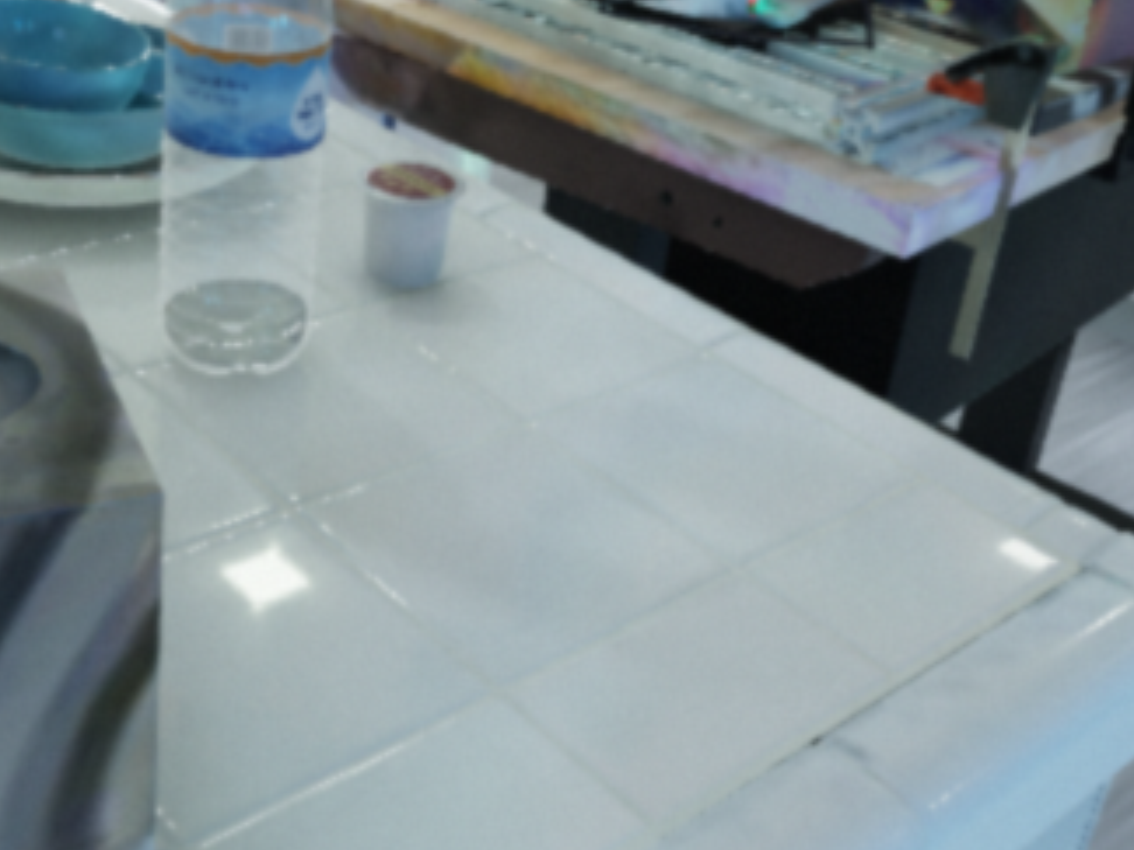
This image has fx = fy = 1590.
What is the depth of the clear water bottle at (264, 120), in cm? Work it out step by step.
Real span ≈ 5.9 cm
Endpoints: (165, 118), (325, 122)
Apparent span = √((325 − 165)² + (122 − 118)²) = 160 px
Depth = focal length × real span ÷ apparent span = 1590 × 5.9 ÷ 160 = 58.6 cm
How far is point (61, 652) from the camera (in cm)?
34.2
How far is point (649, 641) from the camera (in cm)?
51.1
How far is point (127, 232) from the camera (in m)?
0.743
